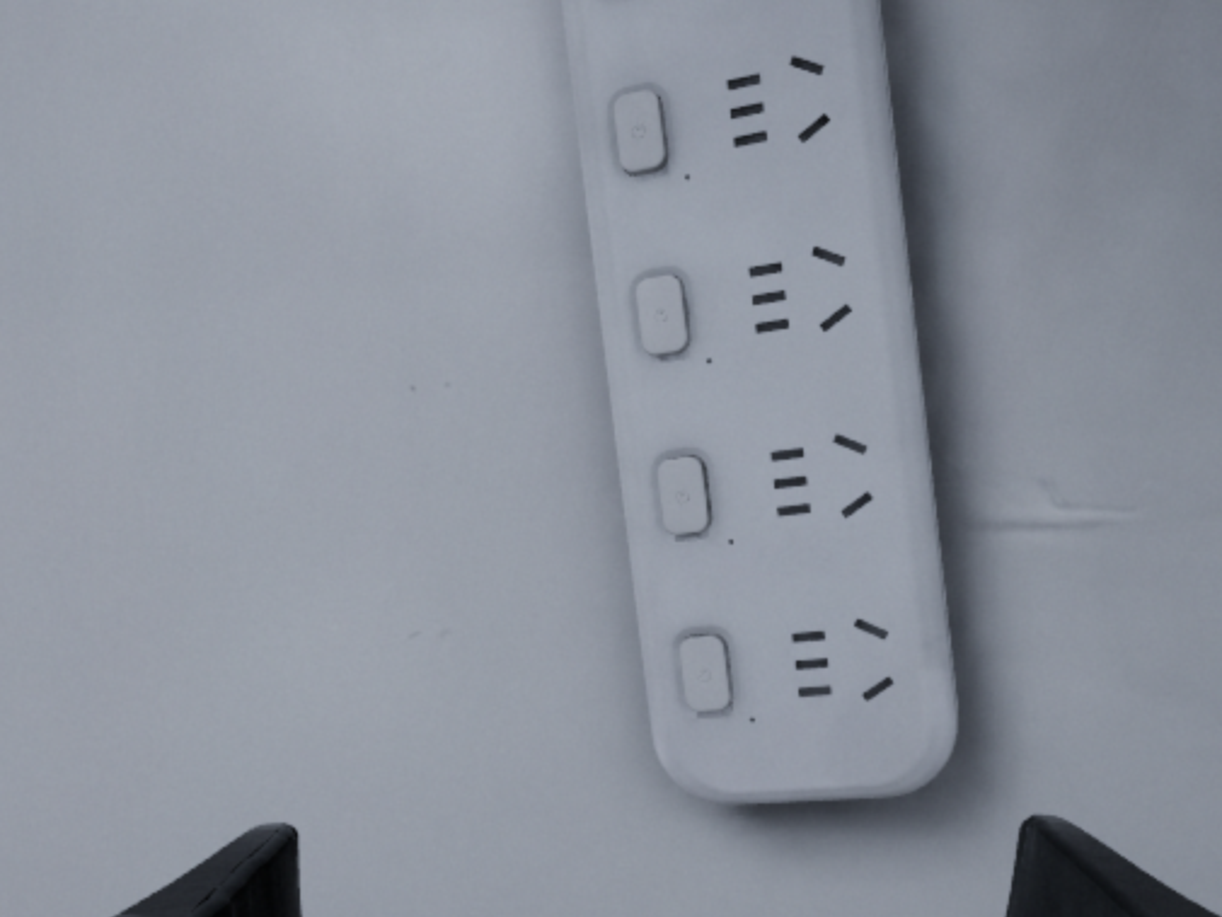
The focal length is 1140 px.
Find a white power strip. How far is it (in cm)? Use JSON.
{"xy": [753, 110], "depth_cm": 25.6}
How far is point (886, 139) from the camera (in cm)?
25.0
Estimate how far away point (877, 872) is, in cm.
28.8
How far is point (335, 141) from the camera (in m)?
0.311
